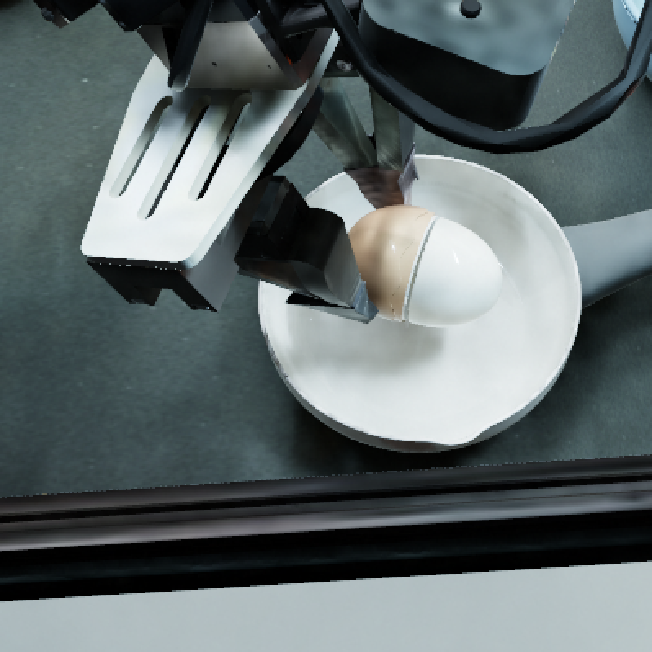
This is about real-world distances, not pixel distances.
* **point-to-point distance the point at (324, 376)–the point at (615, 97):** 21.0 cm.
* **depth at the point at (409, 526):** 42.3 cm.
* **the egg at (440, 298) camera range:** 42.1 cm.
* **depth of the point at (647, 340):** 46.5 cm.
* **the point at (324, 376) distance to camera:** 46.3 cm.
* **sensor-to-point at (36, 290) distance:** 49.3 cm.
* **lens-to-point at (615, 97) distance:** 27.8 cm.
